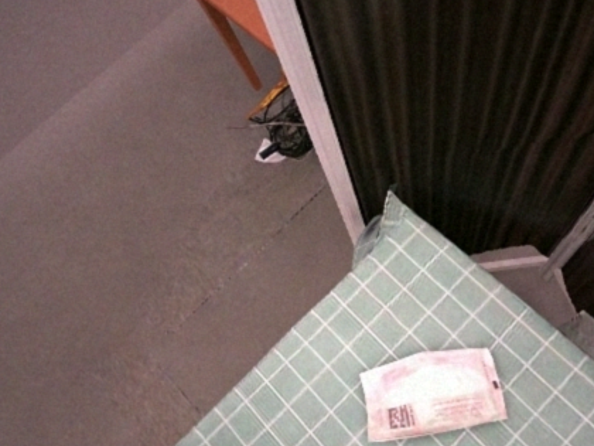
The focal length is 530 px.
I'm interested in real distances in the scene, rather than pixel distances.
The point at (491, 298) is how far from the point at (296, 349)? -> Approximately 0.286 m
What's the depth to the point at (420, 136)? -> Approximately 0.726 m
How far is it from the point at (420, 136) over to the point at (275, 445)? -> Approximately 0.465 m
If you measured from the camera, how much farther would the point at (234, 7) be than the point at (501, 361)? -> Approximately 0.662 m
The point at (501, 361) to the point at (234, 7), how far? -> Approximately 1.060 m
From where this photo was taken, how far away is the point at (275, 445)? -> Approximately 0.719 m
